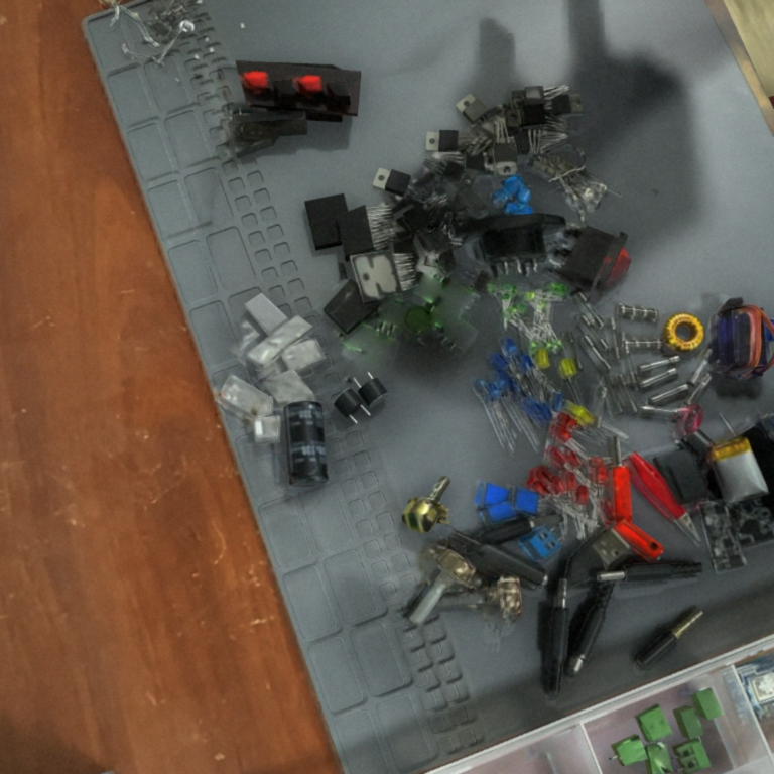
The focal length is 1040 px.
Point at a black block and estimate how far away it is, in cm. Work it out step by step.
Pixel: (346, 308)
Edge pixels: (337, 293), (365, 319)
Span in the image = sqrt((365 - 337)**2 + (319 - 293)**2) = 38 px
Actual span ~ 1.9 cm
Depth = focal length * actual span / span in the image = 1040 * 1.9 / 38 = 52.0 cm
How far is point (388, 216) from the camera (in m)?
0.517
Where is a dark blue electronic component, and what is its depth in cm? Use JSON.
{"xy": [741, 347], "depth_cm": 48.6}
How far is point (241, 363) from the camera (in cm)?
50.7
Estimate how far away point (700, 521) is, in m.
0.486
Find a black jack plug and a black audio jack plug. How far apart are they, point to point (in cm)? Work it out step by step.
Black jack plug: at (591, 624), depth ~ 46.8 cm
Black audio jack plug: at (670, 640), depth ~ 46.8 cm
Gap across the image ~ 3.6 cm
Depth gap = 46.8 - 46.8 = 0.0 cm
Total distance = sqrt(gap across the image**2 + depth gap**2) = sqrt(3.6**2 + 0.0**2) = 3.6 cm
